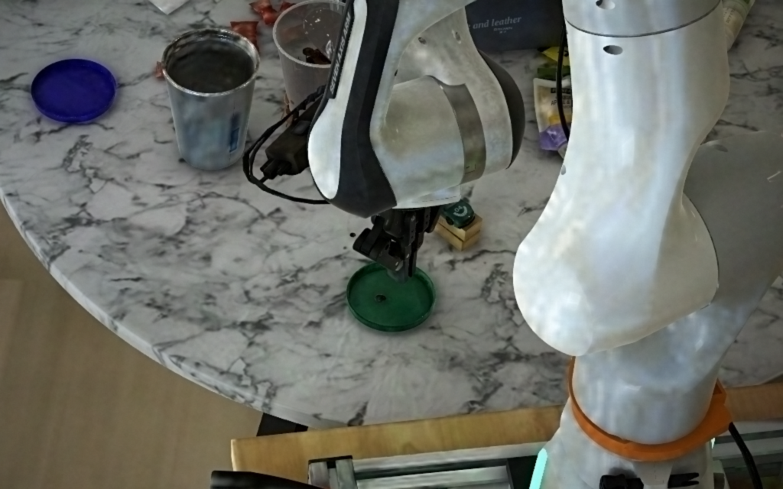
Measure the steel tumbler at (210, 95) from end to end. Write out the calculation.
Actual size ≈ 14.2 cm
Edges: (210, 28), (210, 169)
Apparent size = 169 − 28 = 141 px
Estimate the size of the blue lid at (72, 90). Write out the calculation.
Actual size ≈ 8.8 cm
Edges: (30, 90), (116, 90)
Apparent size = 116 − 30 = 86 px
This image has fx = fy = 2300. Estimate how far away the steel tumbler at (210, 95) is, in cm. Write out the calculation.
Distance = focal length × actual size ÷ apparent size = 2300 × 14.2 ÷ 141 = 231.6 cm
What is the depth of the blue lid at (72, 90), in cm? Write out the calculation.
Distance = focal length × actual size ÷ apparent size = 2300 × 8.8 ÷ 86 = 235.3 cm
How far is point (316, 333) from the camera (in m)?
2.185
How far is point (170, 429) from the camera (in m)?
3.032
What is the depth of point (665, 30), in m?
1.561
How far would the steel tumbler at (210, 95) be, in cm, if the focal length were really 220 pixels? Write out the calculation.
Distance = focal length × actual size ÷ apparent size = 220 × 14.2 ÷ 141 = 22.2 cm
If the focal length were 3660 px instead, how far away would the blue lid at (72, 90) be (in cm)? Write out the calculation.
Distance = focal length × actual size ÷ apparent size = 3660 × 8.8 ÷ 86 = 374.5 cm
